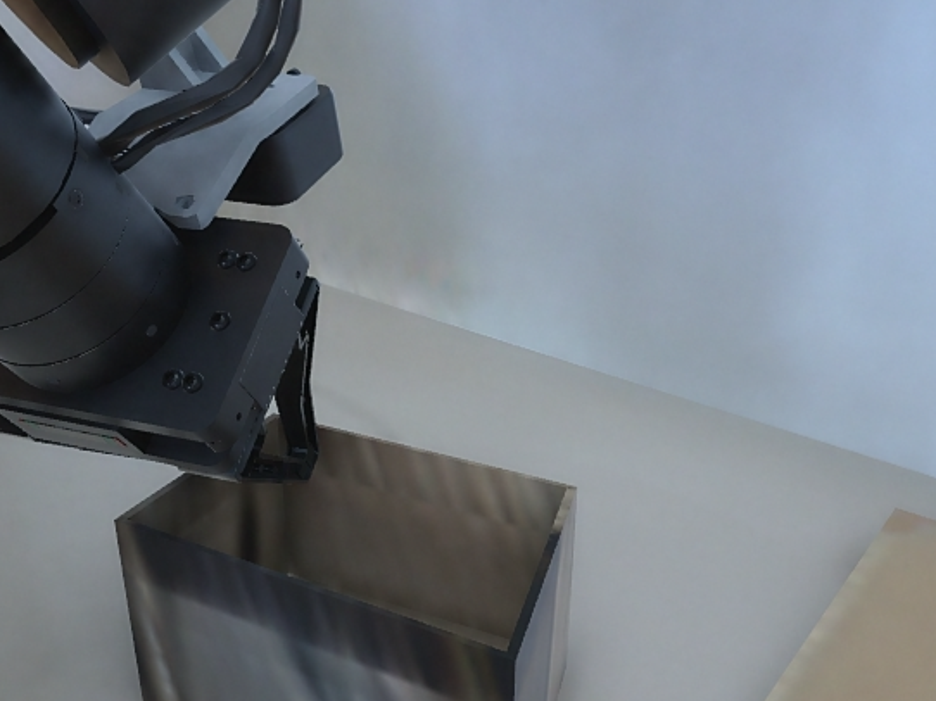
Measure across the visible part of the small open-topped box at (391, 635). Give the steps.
Actual size ~ 14.3 cm
Edges: (120, 558), (561, 684)
Size in the image = sqrt((561 - 120)**2 + (684 - 558)**2) = 459 px
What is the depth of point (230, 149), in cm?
30.5
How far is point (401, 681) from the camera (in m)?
0.300
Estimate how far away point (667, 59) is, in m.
0.550
